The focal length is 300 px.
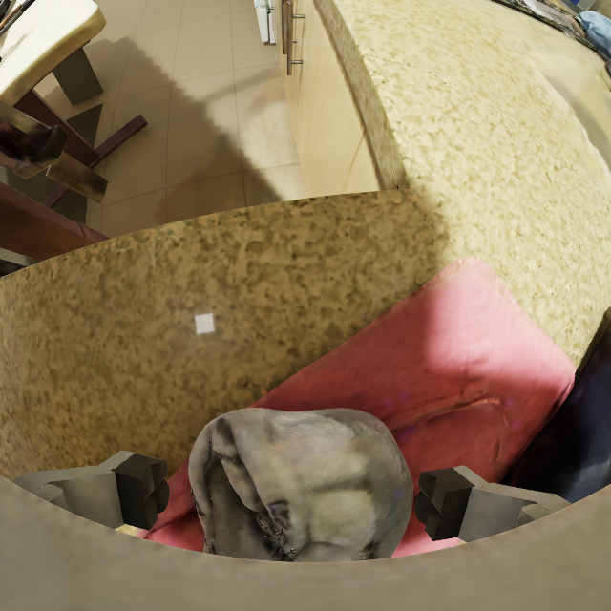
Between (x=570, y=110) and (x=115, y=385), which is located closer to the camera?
(x=115, y=385)

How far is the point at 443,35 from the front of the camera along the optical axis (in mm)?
167

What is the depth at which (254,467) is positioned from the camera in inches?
3.15

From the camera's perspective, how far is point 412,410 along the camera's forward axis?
0.427 ft

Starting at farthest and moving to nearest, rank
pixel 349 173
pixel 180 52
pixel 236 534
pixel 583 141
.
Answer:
pixel 180 52 → pixel 349 173 → pixel 583 141 → pixel 236 534

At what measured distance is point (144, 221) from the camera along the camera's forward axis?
1.01 meters

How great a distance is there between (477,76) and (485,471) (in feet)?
0.90

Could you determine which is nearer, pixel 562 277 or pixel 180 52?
pixel 562 277

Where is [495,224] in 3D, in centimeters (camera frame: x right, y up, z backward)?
(11.2, 4.8, -15.0)

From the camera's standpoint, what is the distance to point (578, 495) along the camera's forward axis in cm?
10.7

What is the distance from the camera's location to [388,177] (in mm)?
180

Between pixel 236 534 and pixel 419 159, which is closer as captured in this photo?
pixel 236 534

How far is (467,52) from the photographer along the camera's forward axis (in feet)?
0.54

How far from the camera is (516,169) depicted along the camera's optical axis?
15.6cm

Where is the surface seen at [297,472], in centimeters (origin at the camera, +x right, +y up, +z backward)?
(-0.2, -5.0, -8.1)

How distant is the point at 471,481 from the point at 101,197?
1.510ft

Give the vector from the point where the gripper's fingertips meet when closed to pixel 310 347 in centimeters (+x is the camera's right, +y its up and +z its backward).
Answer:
(0.6, 3.7, -6.1)

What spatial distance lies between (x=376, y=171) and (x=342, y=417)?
260 mm

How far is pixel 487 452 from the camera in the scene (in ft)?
0.43

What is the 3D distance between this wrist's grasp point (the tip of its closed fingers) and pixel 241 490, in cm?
1.6

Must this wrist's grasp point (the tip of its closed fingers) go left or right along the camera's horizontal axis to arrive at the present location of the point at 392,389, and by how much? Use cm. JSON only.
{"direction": "right", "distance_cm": 4.3}

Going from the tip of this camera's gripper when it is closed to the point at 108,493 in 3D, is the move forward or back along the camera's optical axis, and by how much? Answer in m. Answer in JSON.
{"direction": "back", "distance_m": 0.023}

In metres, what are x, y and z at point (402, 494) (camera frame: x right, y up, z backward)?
(0.036, -0.071, -0.095)

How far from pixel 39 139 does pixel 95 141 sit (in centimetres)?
125.6

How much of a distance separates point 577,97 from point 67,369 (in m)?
0.50

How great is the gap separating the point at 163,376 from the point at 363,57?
0.778ft

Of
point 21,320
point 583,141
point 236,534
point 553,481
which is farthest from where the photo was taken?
point 583,141
